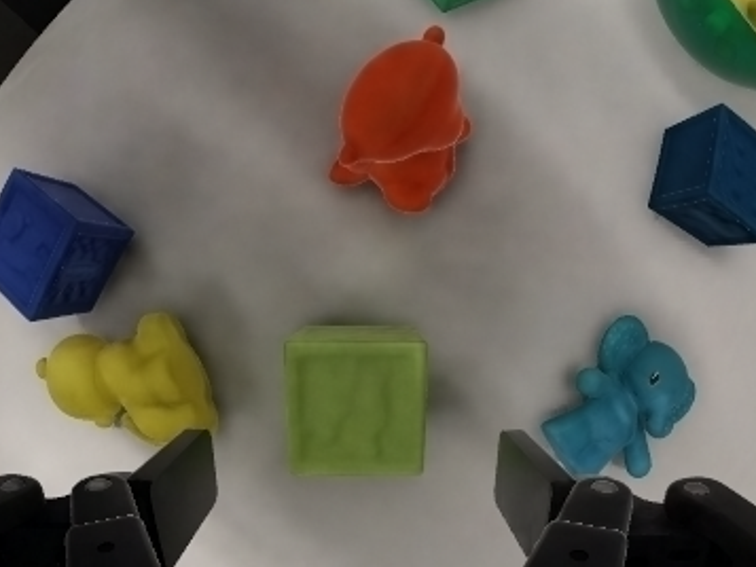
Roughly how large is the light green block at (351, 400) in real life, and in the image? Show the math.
Actual size: about 5.3 cm
Edges: (286, 400), (425, 400)
Size in pixels = 425 - 286 = 139 px
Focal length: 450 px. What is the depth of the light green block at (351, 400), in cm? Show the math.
Distance = focal length * actual size / size in pixels = 450 * 5.3 / 139 = 17.2 cm
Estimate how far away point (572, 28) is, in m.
0.19
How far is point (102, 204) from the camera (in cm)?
20.9
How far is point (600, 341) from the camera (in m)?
0.22
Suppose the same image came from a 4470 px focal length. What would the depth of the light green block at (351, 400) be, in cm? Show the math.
Distance = focal length * actual size / size in pixels = 4470 * 5.3 / 139 = 170.4 cm
